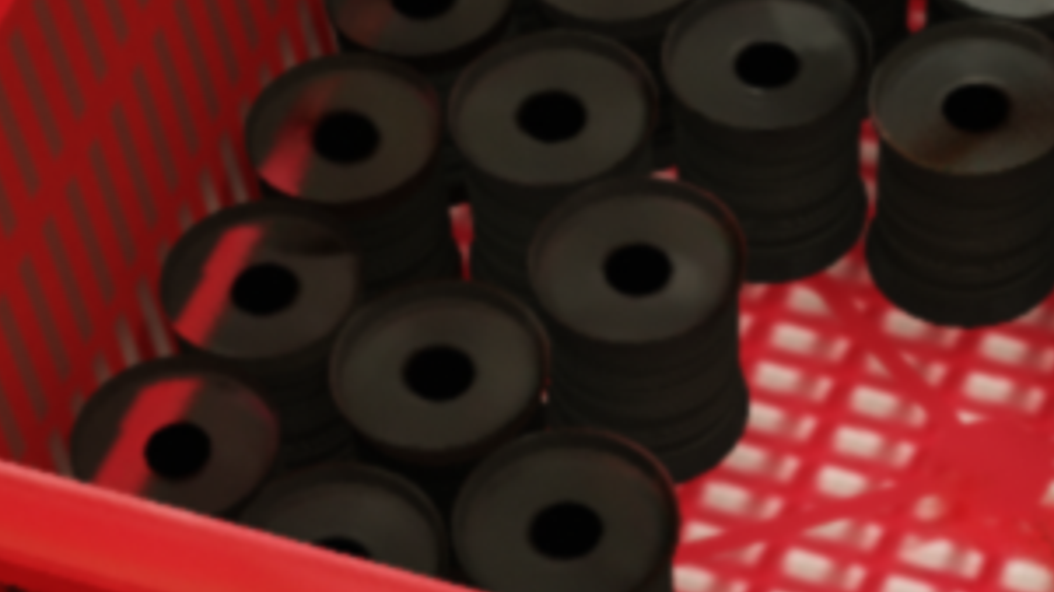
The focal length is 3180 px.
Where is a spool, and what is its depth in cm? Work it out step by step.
Location: (789, 117)
Edges: (676, 131), (860, 131)
Span in the image = 860 - 676 = 184 px
True span ≈ 2.7 cm
Depth = focal length · true span / span in the image = 3180 · 2.7 / 184 = 46.7 cm
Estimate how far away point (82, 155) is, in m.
0.431
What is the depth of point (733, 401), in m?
0.455
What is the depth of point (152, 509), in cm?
35.5
